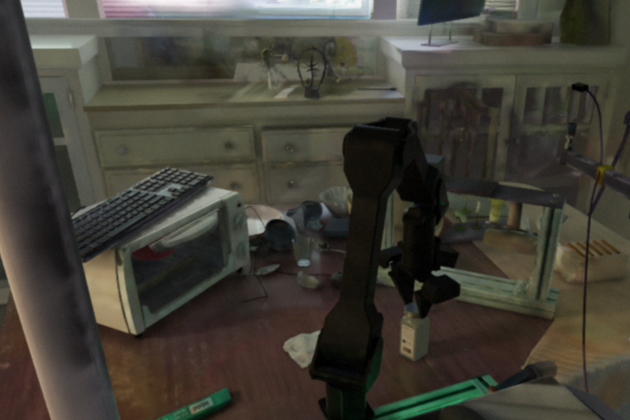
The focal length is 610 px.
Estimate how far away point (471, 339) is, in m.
1.263
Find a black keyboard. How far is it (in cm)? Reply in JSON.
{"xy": [139, 212], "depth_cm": 122.5}
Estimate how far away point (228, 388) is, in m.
1.098
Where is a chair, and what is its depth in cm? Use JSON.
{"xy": [447, 93], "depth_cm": 270.5}
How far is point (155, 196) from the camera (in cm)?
130.2
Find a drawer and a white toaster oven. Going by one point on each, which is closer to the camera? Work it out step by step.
Drawer: pixel (231, 144), depth ~ 264.7 cm
White toaster oven: pixel (194, 252), depth ~ 128.8 cm
Compare the depths: 128.8 < 264.7
Closer to the camera: white toaster oven
